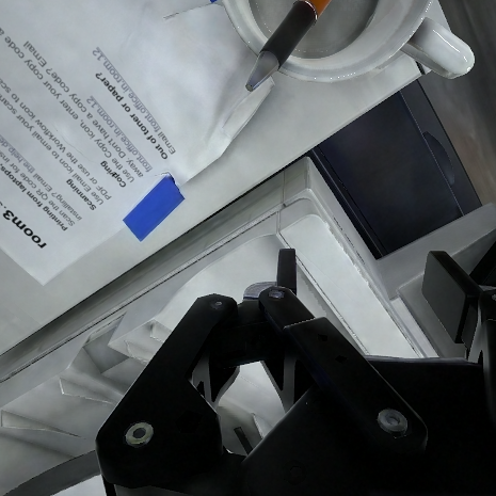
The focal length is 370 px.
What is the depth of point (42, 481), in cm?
25.8
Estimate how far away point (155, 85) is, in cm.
25.7
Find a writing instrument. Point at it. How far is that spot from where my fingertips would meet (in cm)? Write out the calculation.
Where the fingertips would meet: pixel (357, 264), depth ≈ 17.0 cm
Writing instrument: pixel (288, 35), depth ≈ 15.6 cm
Ahead = object depth − fingertip depth = 15.6 − 17.0 = -1.4 cm
Right of the fingertips ≈ -3.2 cm
Down from the fingertips ≈ -9.7 cm
Distance = √(ahead² + right² + down²) = √((-1.4)² + (-3.2)² + (-9.7)²) = 10.3 cm
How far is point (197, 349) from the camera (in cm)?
9.5
